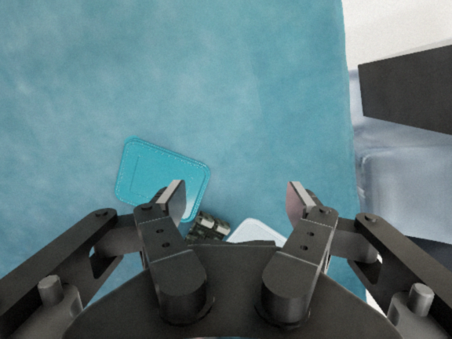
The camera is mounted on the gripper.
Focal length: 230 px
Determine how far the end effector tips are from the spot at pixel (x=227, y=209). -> The spot at pixel (x=227, y=209) is 244 mm away.
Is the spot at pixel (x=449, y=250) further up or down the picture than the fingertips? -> The spot at pixel (x=449, y=250) is further down in the picture.
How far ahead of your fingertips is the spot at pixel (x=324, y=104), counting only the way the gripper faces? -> Looks like 203 mm.
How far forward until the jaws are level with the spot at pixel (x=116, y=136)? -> Still 210 mm.
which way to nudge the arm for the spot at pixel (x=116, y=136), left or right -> Left, judging by the image.
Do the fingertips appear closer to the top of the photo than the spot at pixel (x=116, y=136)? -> No.
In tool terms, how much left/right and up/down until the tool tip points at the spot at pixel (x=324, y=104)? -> Needs 127 mm right and 50 mm up to point at the spot at pixel (x=324, y=104).
